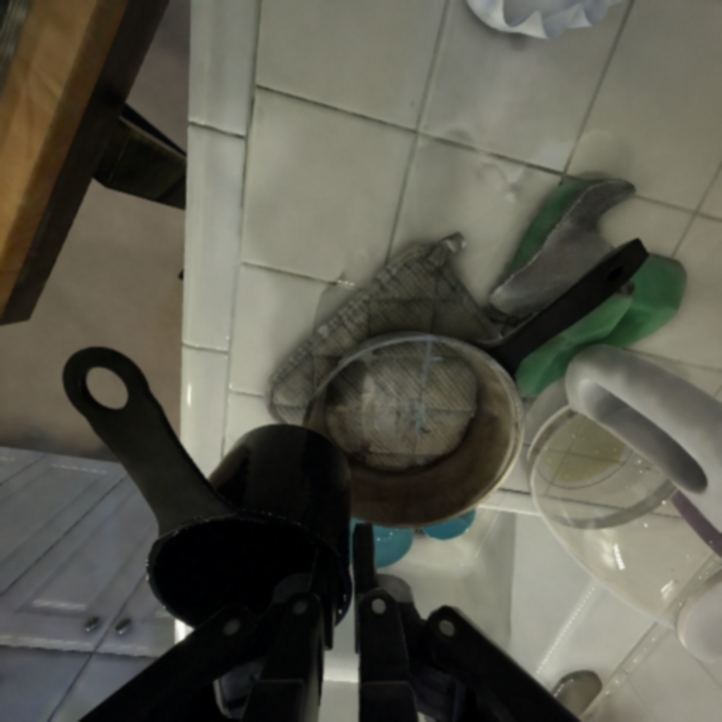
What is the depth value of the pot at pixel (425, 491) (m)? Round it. 0.26
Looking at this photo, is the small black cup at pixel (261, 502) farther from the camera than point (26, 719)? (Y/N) N
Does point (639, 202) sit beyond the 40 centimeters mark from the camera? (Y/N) N
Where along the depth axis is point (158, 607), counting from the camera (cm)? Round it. 81
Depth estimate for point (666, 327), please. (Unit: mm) 252
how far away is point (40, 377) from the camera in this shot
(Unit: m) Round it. 1.20
